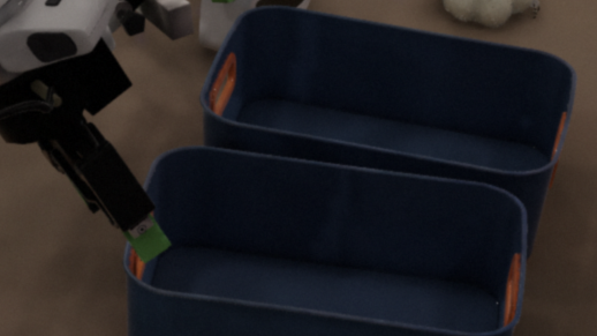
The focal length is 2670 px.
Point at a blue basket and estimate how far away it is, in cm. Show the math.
Location: (236, 295)
Edge pixels: (122, 263), (519, 319)
Apparent span = √((519 − 122)² + (319 − 263)²) = 401 px
Real span ≈ 28.6 cm
Distance = focal length × real span ÷ apparent span = 2670 × 28.6 ÷ 401 = 190.4 cm
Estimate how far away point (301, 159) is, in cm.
199.8
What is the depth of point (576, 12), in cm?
244.2
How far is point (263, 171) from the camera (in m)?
2.004
